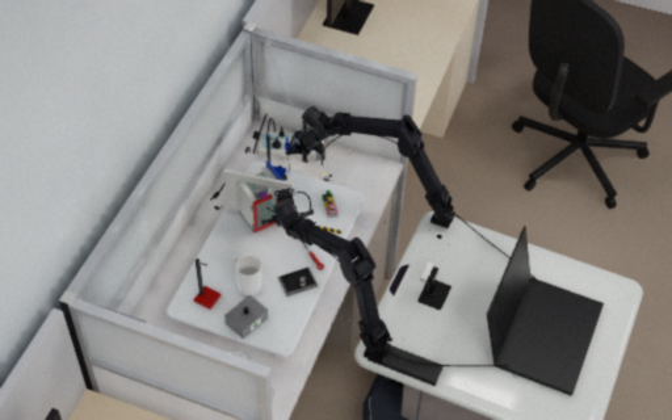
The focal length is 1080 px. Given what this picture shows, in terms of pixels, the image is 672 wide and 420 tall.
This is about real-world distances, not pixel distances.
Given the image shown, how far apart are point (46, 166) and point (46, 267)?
0.334 m

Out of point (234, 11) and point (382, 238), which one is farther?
point (382, 238)

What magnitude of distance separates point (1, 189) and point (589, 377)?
188.9 centimetres

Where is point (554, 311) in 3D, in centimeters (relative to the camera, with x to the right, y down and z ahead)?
(72.2, 33.6, 355.5)

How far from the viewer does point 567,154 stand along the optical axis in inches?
192.71

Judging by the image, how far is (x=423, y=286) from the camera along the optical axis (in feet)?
11.905

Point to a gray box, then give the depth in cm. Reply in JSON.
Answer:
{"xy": [238, 318], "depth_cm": 342.4}

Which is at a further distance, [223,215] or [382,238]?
[382,238]

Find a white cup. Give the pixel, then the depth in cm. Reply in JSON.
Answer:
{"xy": [252, 280], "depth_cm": 346.3}

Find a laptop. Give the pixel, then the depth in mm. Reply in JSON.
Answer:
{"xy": [540, 339], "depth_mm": 3485}

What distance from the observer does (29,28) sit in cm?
260.2

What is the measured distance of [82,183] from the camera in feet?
10.246

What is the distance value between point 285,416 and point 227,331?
0.338 m

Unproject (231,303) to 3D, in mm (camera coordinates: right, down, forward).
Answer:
(-341, 307, 3519)

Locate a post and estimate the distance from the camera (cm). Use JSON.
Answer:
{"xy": [209, 299], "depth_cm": 351.1}

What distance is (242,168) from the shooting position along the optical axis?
156.25 inches

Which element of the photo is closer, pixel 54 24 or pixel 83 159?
pixel 54 24

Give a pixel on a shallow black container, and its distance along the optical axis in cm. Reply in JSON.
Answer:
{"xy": [293, 284], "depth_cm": 356.5}

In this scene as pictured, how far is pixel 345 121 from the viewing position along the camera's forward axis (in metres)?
3.569

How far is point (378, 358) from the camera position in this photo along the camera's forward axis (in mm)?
3401

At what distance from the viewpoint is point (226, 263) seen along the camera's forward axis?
3.622 metres

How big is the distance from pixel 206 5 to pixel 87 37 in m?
0.810
